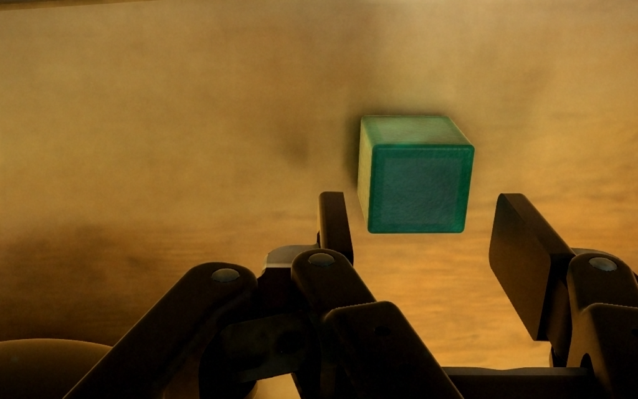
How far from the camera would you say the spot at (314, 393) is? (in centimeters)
Around 11.9cm
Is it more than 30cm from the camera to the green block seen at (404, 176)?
No
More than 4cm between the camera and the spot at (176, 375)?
Yes
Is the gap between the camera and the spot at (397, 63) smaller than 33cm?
Yes
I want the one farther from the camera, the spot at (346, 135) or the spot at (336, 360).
The spot at (346, 135)
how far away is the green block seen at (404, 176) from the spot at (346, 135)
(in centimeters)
Around 3.3cm
